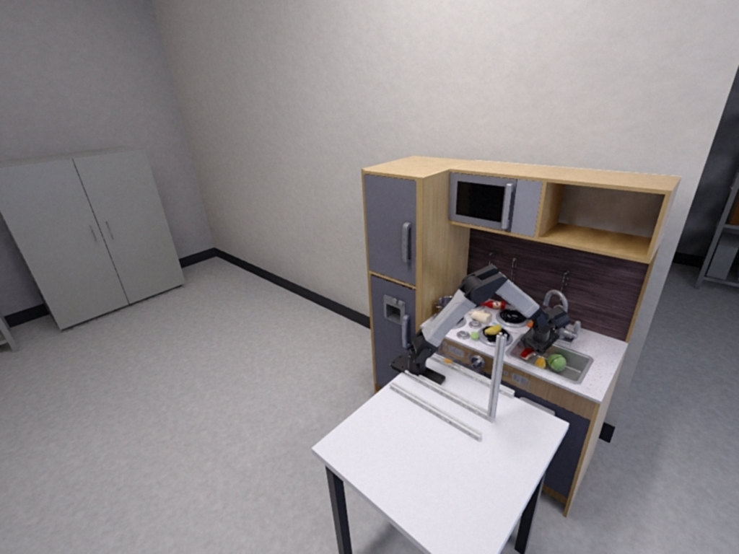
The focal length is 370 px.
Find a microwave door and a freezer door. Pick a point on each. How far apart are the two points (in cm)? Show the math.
Microwave door: pixel (475, 200), depth ≈ 140.3 cm
Freezer door: pixel (388, 199), depth ≈ 145.7 cm
Gap across the image ≈ 32.6 cm
Depth gap = 145.7 − 140.3 = 5.4 cm
Distance = √(gap across the image² + depth gap²) = √(32.6² + 5.4²) = 33.0 cm
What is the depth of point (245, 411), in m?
2.01
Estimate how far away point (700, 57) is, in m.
1.09
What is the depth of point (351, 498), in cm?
154.9
